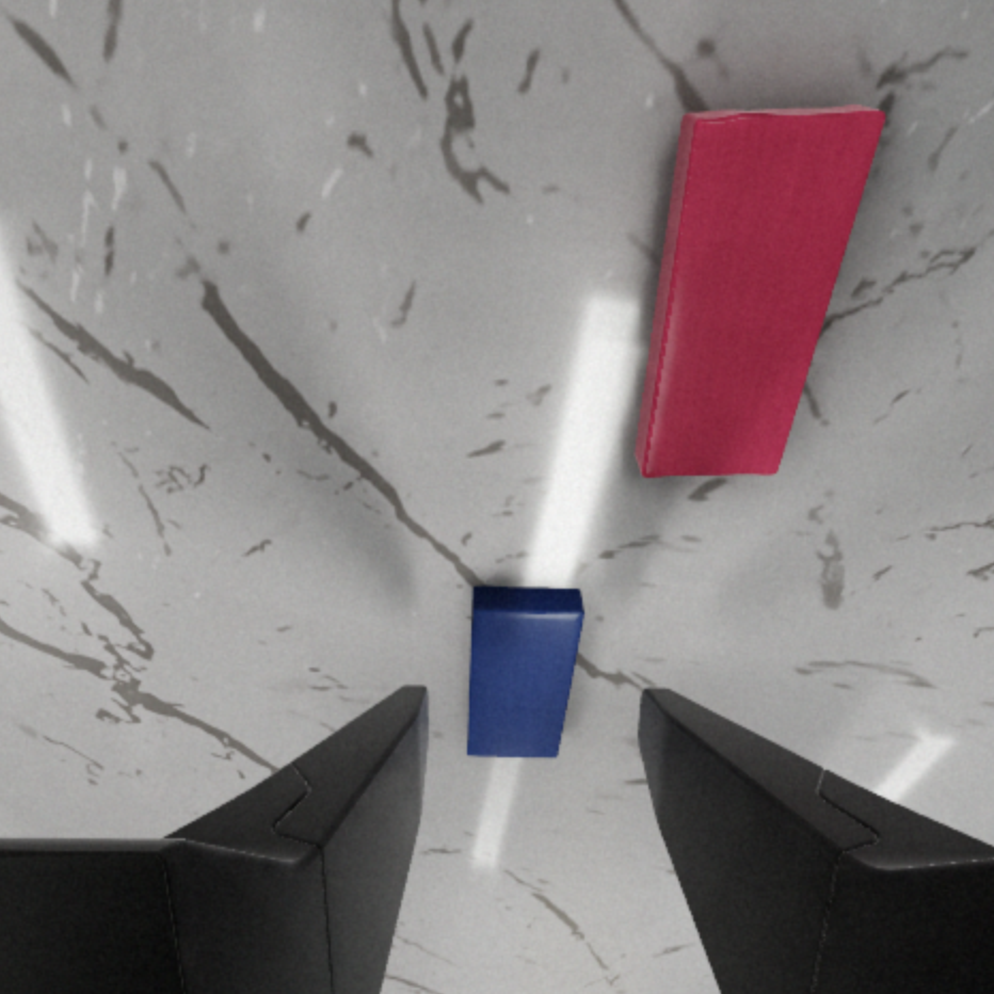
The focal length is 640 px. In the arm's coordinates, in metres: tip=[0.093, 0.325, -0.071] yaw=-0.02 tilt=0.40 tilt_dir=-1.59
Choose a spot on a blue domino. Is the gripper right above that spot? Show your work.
Blue domino: at (534, 628)
Going straight down, the gripper lands at: (529, 660)
Error right in the image ~ 0.001 m
Error up in the image ~ 0.009 m
Image right, in the arm's axes = (cos(yaw), sin(yaw)) = (cos(-0.02), sin(-0.02)) = (1.000, -0.020)
Image up, in the arm's axes = (-sin(yaw), cos(yaw)) = (0.020, 1.000)
Move = error right * image right + error up * image up = 0.001 * (1.000, -0.020) + 0.009 * (0.020, 1.000) = (0.001, 0.009) m
Goal = tip + move = (0.093, 0.325) + (0.001, 0.009) = (0.094, 0.334) m
Length of the move = sqrt(0.001**2 + 0.009**2) = 0.009 m
Lined up (within 0.02 m)? 0.009 < 0.02, so yes
